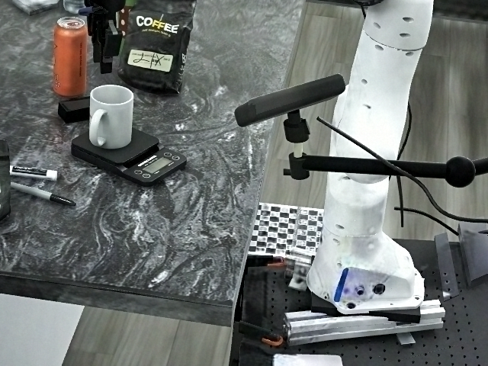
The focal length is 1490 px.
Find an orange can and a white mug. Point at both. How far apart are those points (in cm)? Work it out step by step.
Orange can: at (71, 64), depth ≈ 299.5 cm
White mug: at (104, 123), depth ≈ 278.7 cm
Difference in the image plane ≈ 15.2 cm
Depth difference = 299.5 − 278.7 = 20.8 cm
Straight-line distance = √(difference in the image plane² + depth difference²) = √(15.2² + 20.8²) = 25.8 cm
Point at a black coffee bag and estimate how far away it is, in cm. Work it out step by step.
Pixel: (152, 57)
Edge pixels: (125, 37), (187, 49)
Apparent size = √((187 − 125)² + (49 − 37)²) = 63 px
Physical size ≈ 13.2 cm
Depth = focal length × physical size ÷ apparent size = 1490 × 13.2 ÷ 63 = 312.2 cm
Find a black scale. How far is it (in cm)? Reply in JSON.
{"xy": [146, 160], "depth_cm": 281.8}
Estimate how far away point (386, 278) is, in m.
2.758
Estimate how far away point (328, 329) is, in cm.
276.8
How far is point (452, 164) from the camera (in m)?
2.182
